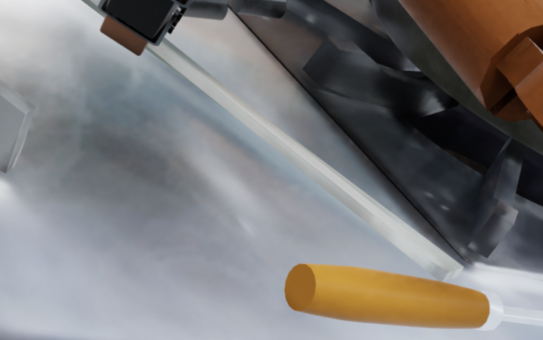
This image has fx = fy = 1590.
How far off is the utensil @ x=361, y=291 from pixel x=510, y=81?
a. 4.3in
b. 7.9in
a.
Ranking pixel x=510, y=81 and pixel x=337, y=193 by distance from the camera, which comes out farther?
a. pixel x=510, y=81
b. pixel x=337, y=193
b.
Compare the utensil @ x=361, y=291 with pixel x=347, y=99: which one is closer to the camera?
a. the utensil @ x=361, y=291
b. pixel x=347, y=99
a.
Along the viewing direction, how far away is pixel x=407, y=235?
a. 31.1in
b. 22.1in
a.
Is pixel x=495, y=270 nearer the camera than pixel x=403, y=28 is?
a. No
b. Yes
b.
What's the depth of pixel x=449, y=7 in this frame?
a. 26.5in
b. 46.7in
a.
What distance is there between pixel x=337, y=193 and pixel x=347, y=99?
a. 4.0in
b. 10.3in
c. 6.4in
c.
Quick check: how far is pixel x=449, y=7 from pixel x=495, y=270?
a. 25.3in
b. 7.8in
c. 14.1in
b.
